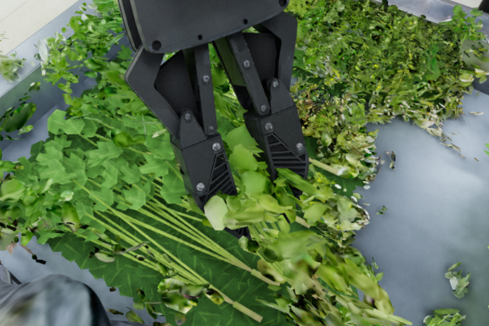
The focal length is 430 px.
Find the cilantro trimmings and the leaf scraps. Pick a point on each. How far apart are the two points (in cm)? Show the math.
Cilantro trimmings: pixel (423, 65), depth ≈ 41.1 cm
Leaf scraps: pixel (461, 288), depth ≈ 34.2 cm
Offset across the image ≈ 19.7 cm
Depth offset = 41.1 − 34.2 = 6.9 cm
Straight-line distance = √(offset across the image² + depth offset²) = √(19.7² + 6.9²) = 20.9 cm
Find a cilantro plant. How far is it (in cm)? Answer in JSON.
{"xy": [303, 263], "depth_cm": 22.1}
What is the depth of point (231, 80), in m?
0.255
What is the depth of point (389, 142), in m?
0.425
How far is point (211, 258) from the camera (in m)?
0.375
